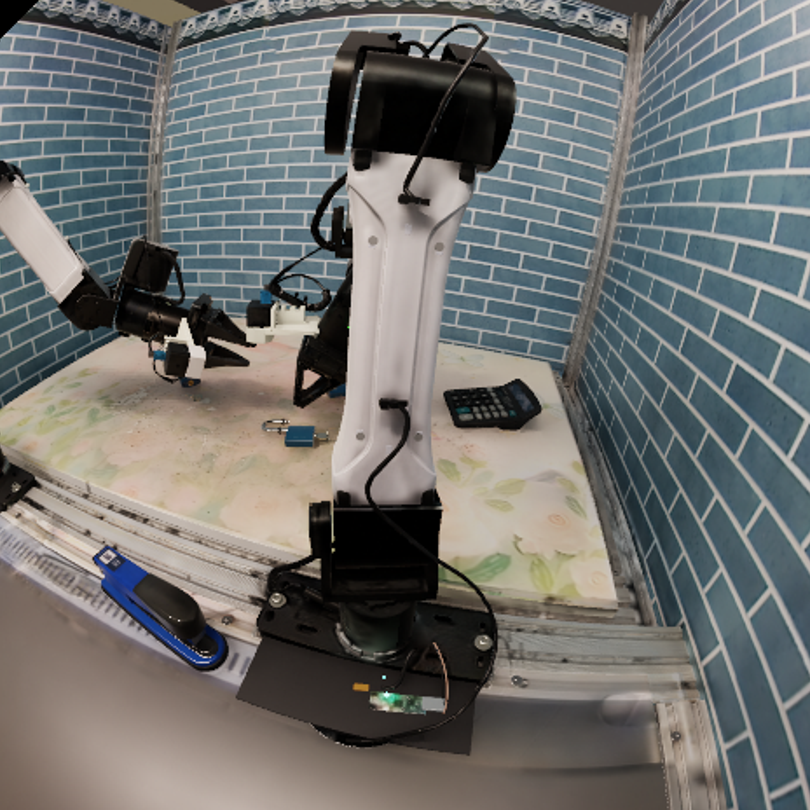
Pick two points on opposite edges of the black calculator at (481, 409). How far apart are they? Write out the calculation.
Actual size: about 14.7 cm
Opposite edges: (450, 415), (538, 401)
Size in the image = sqrt((538 - 450)^2 + (415 - 401)^2) = 89 px
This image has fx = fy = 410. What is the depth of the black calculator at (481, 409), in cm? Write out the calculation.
Distance = focal length * actual size / size in the image = 410 * 14.7 / 89 = 67.7 cm
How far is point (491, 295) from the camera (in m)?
0.925
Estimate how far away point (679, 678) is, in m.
0.299
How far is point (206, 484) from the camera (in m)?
0.445
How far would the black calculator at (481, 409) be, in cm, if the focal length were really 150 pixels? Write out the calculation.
Distance = focal length * actual size / size in the image = 150 * 14.7 / 89 = 24.8 cm
